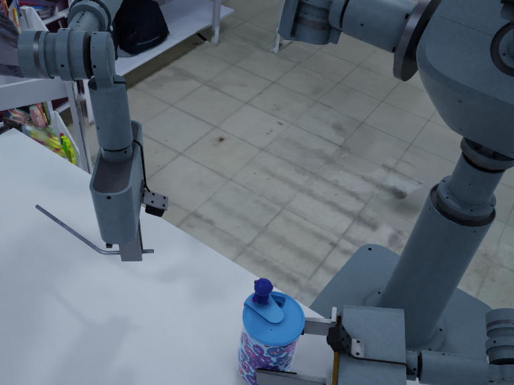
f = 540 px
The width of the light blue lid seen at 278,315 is 8.1 centimetres.
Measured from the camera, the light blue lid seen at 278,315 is 67.8 centimetres away.
